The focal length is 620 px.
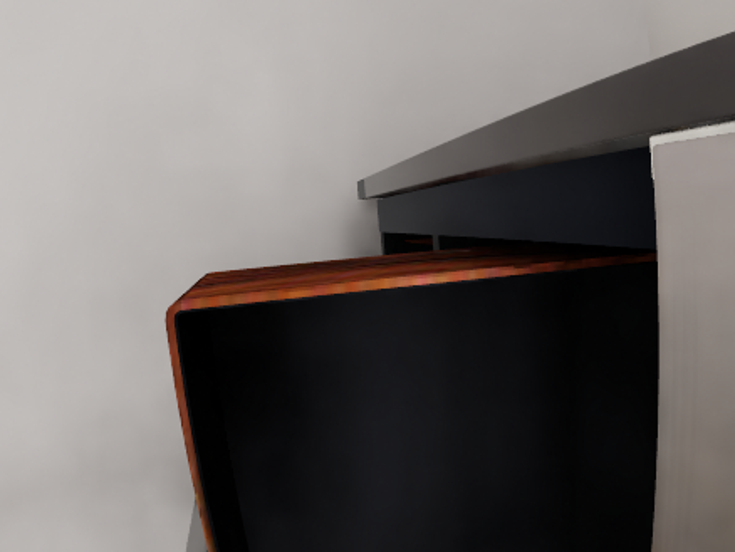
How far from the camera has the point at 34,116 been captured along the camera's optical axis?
429 millimetres

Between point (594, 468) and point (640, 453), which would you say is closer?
point (640, 453)

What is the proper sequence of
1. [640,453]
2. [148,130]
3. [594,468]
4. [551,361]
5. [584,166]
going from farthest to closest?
[148,130] → [551,361] → [594,468] → [640,453] → [584,166]

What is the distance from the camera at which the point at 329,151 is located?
472mm

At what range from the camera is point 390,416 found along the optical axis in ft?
1.034

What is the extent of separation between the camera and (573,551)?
1.111 feet

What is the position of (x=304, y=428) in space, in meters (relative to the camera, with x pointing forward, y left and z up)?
(0.308, 0.033, -0.077)

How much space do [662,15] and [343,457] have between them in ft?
1.534

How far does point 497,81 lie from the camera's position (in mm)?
490

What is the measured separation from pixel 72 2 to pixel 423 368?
0.391 meters

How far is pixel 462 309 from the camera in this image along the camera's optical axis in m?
0.318

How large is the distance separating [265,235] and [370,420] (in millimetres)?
203

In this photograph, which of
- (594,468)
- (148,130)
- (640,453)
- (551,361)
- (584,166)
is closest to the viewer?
(584,166)

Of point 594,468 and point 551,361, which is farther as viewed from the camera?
point 551,361

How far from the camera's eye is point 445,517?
0.326m

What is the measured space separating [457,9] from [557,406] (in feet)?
1.094

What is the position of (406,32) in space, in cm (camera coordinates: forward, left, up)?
(47.4, -2.8, 19.7)

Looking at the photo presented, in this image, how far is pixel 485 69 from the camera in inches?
19.20

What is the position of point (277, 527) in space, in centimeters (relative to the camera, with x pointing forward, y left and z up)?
(30.9, 5.0, -13.3)

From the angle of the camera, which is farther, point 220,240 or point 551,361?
point 220,240

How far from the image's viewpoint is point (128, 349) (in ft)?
1.497

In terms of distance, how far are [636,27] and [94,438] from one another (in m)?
0.596

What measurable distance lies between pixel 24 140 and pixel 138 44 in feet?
0.379
